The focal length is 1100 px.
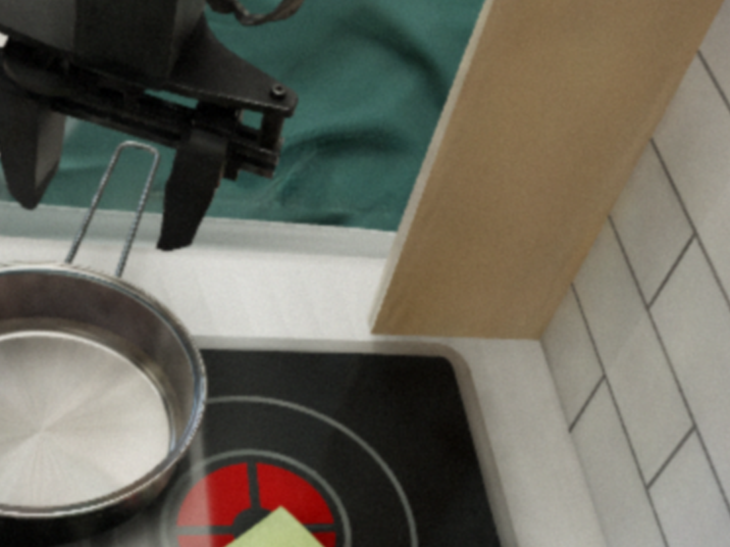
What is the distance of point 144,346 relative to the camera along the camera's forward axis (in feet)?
1.268

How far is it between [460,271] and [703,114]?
0.362 ft

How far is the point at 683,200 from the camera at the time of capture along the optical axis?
0.355 m

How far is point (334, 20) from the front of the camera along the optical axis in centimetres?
132.7

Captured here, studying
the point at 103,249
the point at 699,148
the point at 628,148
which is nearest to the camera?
the point at 699,148

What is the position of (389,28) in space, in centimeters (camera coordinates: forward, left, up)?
(133.0, -3.1, 29.1)

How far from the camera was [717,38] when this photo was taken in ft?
1.123

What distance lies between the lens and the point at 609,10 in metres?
0.337

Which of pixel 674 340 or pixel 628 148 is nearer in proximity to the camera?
pixel 674 340

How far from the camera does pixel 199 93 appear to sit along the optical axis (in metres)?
0.327

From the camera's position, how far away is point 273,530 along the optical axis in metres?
0.348

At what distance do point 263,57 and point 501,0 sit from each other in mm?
936

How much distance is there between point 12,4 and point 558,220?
0.194 meters

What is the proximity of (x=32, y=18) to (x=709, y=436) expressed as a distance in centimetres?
23.6

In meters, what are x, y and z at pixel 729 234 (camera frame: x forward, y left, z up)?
(0.329, -0.111, 0.012)

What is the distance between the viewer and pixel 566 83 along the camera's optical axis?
0.355 metres

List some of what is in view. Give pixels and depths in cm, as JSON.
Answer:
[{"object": "silver pot", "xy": [63, 444], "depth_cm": 36.2}]

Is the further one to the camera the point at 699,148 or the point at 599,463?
the point at 599,463
